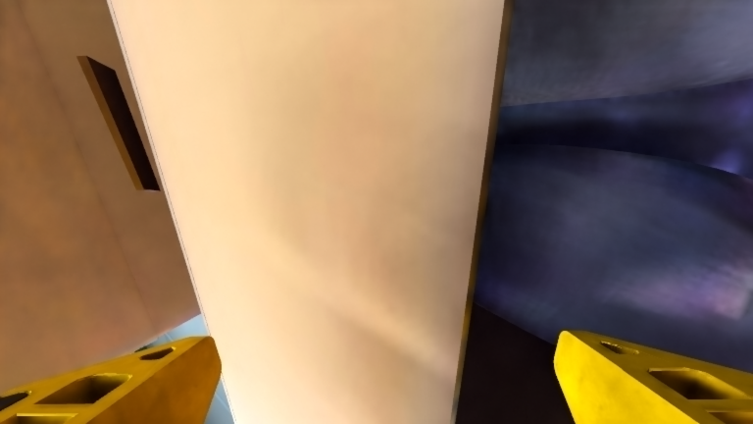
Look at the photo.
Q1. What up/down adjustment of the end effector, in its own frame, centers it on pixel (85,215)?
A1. down 6.3 cm

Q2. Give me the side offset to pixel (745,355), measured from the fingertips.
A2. right 23.7 cm

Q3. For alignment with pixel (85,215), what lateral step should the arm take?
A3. left 28.9 cm

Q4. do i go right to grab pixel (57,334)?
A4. nope

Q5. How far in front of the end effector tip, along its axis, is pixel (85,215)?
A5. roughly 21.6 cm

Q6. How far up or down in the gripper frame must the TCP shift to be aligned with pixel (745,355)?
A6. down 10.2 cm

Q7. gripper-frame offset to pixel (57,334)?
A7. left 30.5 cm, down 16.0 cm and forward 16.1 cm

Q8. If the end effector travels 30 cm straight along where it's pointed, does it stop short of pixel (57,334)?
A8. nope

